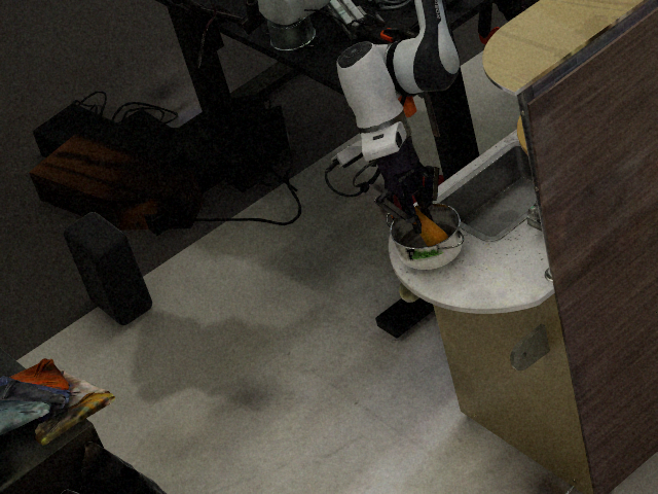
Could you estimate how far the crumpled cloths seen at (53,407) is from the camera?

about 10ft

What's the distance to the spot at (625,479) from the camera position?

about 11ft

Say the depth of the spot at (313,136).

about 15ft

